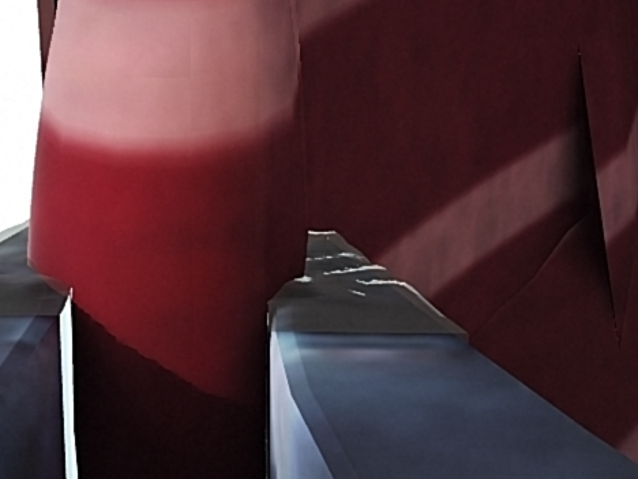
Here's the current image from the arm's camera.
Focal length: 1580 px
Q: Which is at less depth: the point at column 98, row 53 or the point at column 528, row 113?
A: point at column 98, row 53
Q: Quick one: the point at column 56, row 326 nearer the lens than the point at column 571, row 60?
A: yep
Q: If I'm looking through this camera, how far away is the point at column 509, row 113 in cm? Leave out the unit.
A: 12.8
Q: From the camera, how far is the point at column 59, row 408 in cm? Leave out the unit.
A: 6.8
Q: Can you tell how far the point at column 127, row 378 is from the camera in cm? Leave out the unit.
A: 6.9
